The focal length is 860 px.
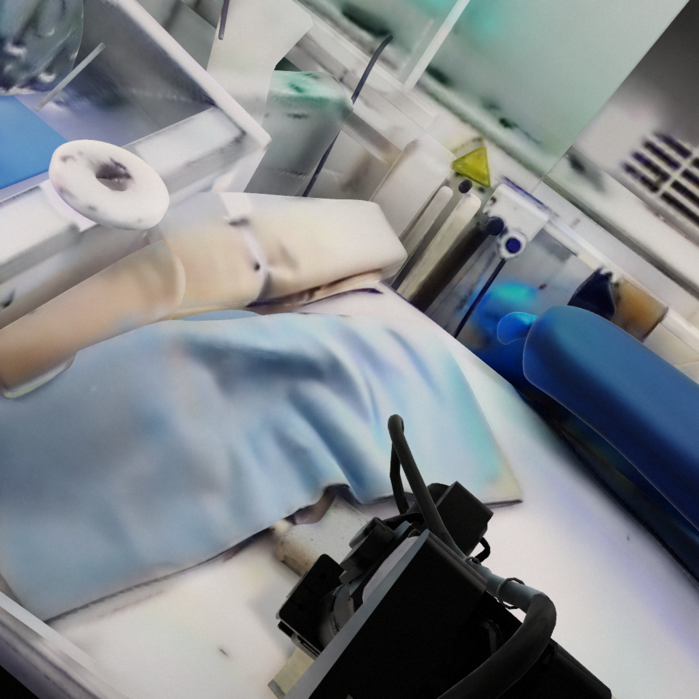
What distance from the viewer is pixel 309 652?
684mm

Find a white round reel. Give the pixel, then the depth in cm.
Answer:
[147,201], 88.0 cm

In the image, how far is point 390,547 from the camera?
0.525 m

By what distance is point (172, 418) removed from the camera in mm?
843

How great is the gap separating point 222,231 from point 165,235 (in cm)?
7.9

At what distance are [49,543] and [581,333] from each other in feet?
2.474

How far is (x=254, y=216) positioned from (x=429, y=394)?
1.070 ft

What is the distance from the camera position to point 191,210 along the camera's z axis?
1.012m

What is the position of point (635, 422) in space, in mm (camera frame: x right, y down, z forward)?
(379, 96, 1140)

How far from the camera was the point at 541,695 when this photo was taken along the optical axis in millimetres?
310

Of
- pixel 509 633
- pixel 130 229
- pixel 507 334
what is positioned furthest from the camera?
pixel 507 334

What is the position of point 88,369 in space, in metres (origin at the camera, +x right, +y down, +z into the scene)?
(-0.244, 0.019, 0.803)

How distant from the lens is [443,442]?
108.9 cm

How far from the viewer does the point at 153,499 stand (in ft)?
2.663

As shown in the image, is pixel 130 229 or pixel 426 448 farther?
pixel 426 448

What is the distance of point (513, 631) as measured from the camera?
0.343 m

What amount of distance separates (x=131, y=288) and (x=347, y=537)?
0.340 meters

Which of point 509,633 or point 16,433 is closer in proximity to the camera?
point 509,633
